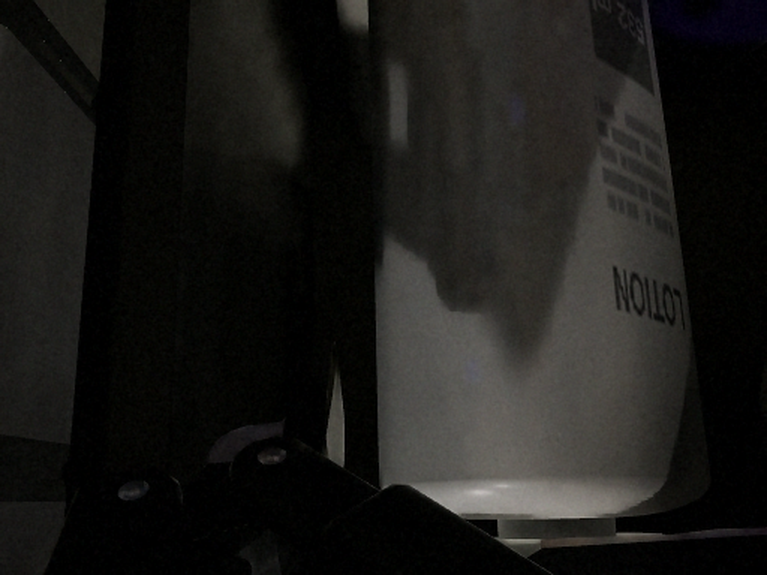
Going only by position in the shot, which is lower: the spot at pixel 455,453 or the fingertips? The spot at pixel 455,453
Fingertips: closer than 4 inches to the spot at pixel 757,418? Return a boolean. False
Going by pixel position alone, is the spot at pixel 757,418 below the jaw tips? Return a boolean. True
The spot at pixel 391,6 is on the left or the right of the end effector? left
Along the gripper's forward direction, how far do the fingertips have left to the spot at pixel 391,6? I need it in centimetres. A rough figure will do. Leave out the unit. 4
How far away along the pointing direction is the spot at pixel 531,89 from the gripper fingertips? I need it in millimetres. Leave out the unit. 13
